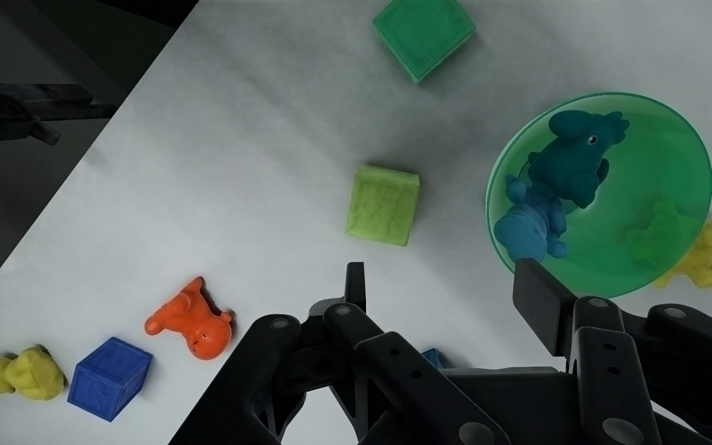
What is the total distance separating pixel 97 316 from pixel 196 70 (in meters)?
0.30

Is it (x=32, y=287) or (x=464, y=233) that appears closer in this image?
(x=464, y=233)

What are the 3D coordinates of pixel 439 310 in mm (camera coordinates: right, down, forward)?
(86, 90, 408)

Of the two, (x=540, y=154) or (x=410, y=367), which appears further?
(x=540, y=154)

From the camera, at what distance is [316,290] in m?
0.42

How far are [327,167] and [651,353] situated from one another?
30.4 cm

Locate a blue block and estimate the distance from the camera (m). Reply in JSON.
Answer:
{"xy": [124, 374], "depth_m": 0.426}

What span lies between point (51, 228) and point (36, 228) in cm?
1.8

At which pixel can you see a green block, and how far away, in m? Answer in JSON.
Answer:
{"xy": [434, 41], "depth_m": 0.290}

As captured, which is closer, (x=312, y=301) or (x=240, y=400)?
(x=240, y=400)

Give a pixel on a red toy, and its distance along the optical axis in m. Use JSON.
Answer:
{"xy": [195, 327], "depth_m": 0.409}

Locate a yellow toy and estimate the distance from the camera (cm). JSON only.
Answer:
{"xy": [47, 378], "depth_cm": 46.7}

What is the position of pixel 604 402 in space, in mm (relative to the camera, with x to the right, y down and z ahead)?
(47, 34, 75)

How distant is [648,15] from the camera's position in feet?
1.04

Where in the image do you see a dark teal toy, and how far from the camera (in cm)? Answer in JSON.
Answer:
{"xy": [584, 168], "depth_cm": 30.1}

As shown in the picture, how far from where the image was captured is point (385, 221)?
331 millimetres

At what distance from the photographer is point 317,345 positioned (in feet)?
0.37

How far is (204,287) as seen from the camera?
0.43 metres

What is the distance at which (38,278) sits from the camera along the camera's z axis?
452 mm

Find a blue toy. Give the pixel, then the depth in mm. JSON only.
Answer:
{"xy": [539, 235], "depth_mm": 296}

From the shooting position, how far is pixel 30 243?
440 mm

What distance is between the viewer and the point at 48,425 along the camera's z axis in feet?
1.69

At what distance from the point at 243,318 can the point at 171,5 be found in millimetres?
545
